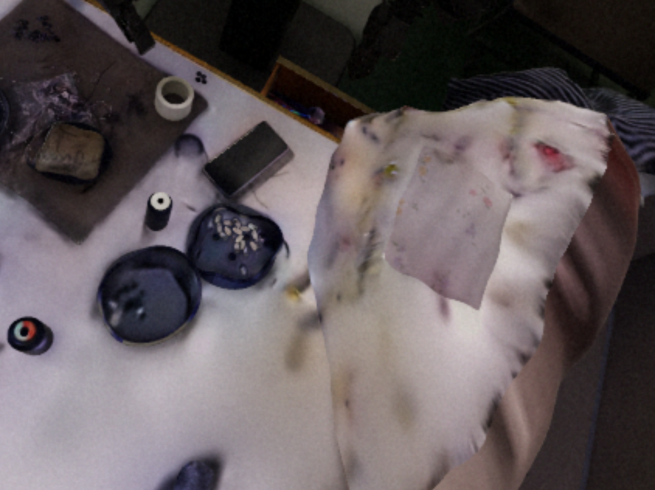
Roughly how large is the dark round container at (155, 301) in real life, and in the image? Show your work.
Physical size ~ 16.0 cm
Opposite edges: (99, 312), (200, 279)
Size in pixels = sqrt((200 - 99)**2 + (312 - 279)**2) = 106 px
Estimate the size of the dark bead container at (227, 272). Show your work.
Physical size ~ 15.5 cm
Opposite edges: (191, 226), (272, 266)
Size in pixels = sqrt((272 - 191)**2 + (266 - 226)**2) = 90 px
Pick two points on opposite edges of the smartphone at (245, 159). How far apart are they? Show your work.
Physical size ~ 7.7 cm
Opposite edges: (232, 143), (259, 176)
Size in pixels = sqrt((259 - 232)**2 + (176 - 143)**2) = 43 px
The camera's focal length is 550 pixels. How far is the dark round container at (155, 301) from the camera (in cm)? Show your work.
Depth = focal length * physical size / size in pixels = 550 * 16.0 / 106 = 83.0 cm
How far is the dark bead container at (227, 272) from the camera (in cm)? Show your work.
Depth = focal length * physical size / size in pixels = 550 * 15.5 / 90 = 94.7 cm
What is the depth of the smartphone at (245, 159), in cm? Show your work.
Depth = focal length * physical size / size in pixels = 550 * 7.7 / 43 = 98.5 cm
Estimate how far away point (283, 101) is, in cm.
123.4
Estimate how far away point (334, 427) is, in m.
0.917
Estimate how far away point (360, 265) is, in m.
0.960
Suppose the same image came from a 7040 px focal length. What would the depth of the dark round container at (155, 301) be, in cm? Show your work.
Depth = focal length * physical size / size in pixels = 7040 * 16.0 / 106 = 1062.6 cm
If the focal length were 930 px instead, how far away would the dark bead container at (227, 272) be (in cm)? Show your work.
Depth = focal length * physical size / size in pixels = 930 * 15.5 / 90 = 160.2 cm
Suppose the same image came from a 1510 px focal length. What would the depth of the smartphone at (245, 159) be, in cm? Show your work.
Depth = focal length * physical size / size in pixels = 1510 * 7.7 / 43 = 270.4 cm
